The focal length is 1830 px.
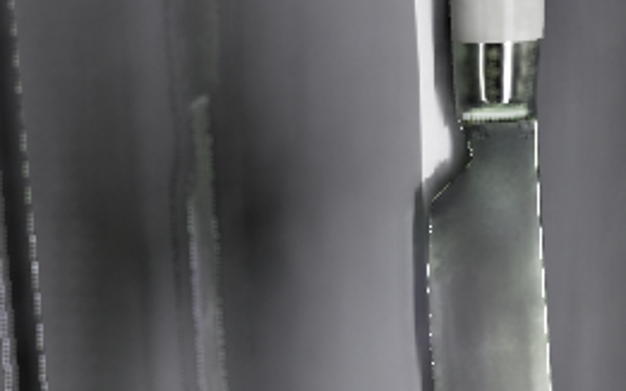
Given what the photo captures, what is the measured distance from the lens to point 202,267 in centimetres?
23.2

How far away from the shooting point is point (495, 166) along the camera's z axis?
0.25 metres

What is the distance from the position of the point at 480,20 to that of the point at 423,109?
1.7cm

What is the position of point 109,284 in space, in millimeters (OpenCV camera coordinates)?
(-22, 9, 197)

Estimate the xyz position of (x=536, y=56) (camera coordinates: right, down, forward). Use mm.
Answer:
(29, -18, 241)

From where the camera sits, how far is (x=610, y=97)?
25.0 centimetres

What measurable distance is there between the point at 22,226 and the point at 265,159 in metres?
0.08

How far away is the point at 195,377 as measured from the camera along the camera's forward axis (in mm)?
232

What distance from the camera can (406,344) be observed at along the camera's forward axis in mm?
255

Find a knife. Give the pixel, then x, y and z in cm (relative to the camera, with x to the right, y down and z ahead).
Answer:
[480, 269], at (2.3, 1.0, 24.9)

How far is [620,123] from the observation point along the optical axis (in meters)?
0.25

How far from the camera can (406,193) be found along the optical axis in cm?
25.1

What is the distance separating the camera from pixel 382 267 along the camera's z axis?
9.93 inches

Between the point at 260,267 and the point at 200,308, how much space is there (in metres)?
0.01

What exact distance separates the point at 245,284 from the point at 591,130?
0.05 m
